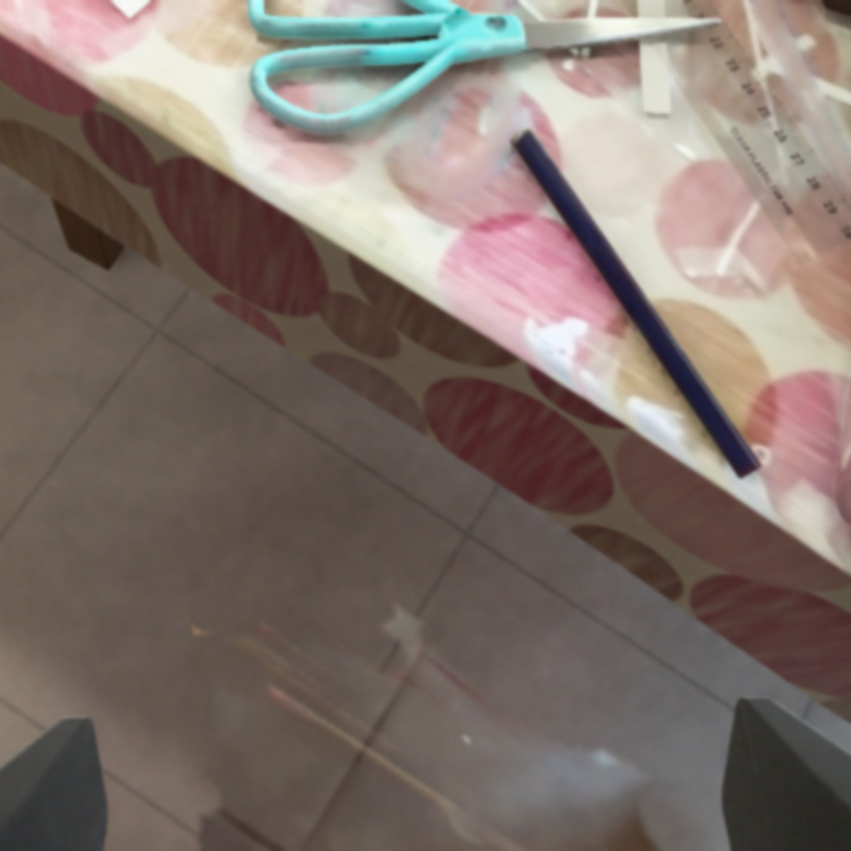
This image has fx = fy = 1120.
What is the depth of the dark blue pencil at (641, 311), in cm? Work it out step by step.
Physical size ≈ 13.5 cm
Edge pixels: (518, 131), (751, 473)
Apparent size = √((751 - 518)² + (473 - 131)²) = 414 px
Depth = focal length × physical size / apparent size = 1120 × 13.5 / 414 = 36.5 cm
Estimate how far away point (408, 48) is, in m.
0.376
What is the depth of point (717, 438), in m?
0.355
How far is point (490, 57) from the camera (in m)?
0.385
